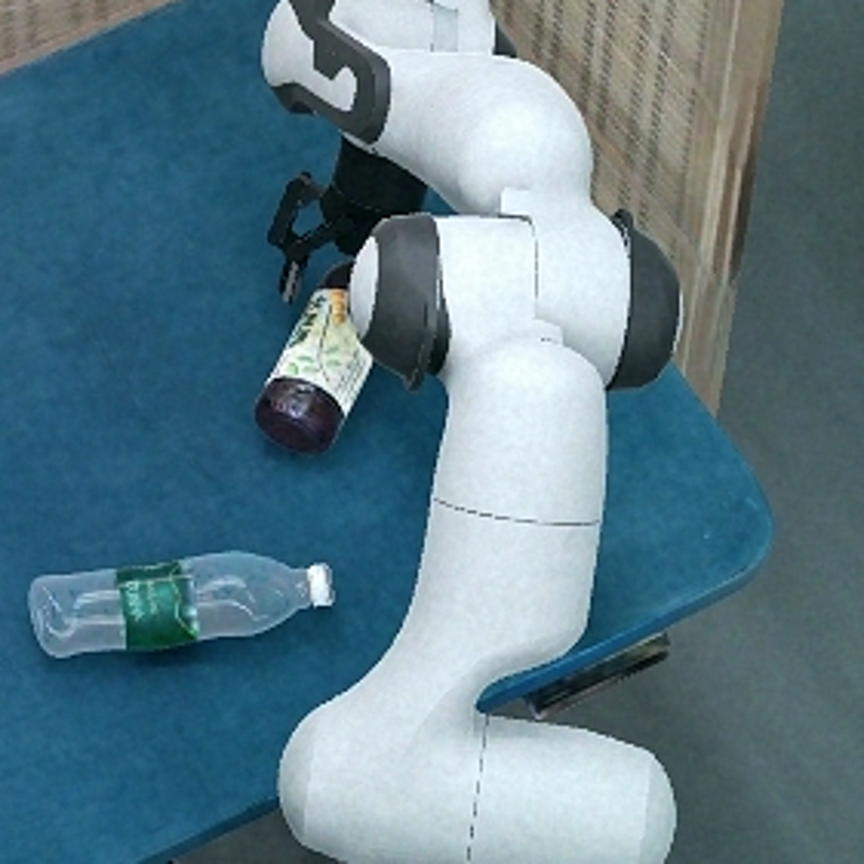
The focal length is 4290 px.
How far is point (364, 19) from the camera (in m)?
3.127
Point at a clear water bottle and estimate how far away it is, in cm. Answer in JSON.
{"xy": [195, 594], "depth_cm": 321.6}
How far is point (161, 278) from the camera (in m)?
3.455
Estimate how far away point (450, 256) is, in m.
2.780
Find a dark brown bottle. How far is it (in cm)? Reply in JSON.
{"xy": [321, 401], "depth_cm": 331.2}
